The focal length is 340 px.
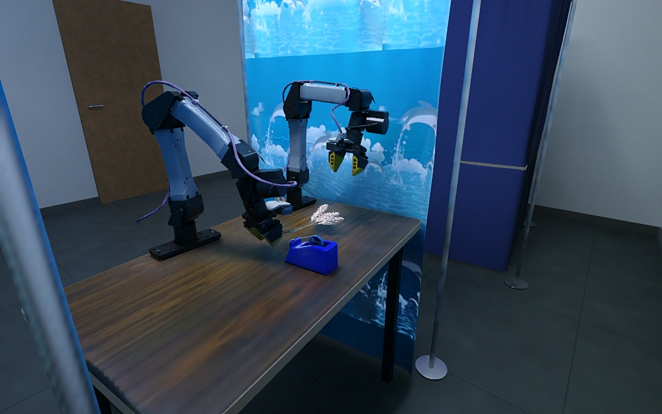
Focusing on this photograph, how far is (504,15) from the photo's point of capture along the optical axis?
1.934 meters

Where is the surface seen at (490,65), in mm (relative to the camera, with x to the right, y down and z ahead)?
(959, -854, 2034)

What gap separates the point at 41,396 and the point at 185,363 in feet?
4.366

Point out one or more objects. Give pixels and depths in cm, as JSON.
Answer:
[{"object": "blue tape dispenser", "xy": [300, 258], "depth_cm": 89.7}]

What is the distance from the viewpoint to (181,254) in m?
0.978

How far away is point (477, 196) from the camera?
88.81 inches

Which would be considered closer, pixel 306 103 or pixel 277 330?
pixel 277 330

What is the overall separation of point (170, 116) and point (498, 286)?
2102mm

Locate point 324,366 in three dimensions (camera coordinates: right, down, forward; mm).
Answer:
(-31, 725, 1539)

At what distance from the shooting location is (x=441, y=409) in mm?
1334

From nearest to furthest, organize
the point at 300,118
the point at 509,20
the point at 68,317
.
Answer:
the point at 68,317, the point at 300,118, the point at 509,20

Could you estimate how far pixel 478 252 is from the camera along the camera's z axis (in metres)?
2.354

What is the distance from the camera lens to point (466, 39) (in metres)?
2.039

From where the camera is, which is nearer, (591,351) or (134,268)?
(134,268)

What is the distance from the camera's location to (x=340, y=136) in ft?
3.368

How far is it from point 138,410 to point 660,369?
208.7 cm

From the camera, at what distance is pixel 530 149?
2.125 meters

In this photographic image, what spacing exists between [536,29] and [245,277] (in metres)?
2.039
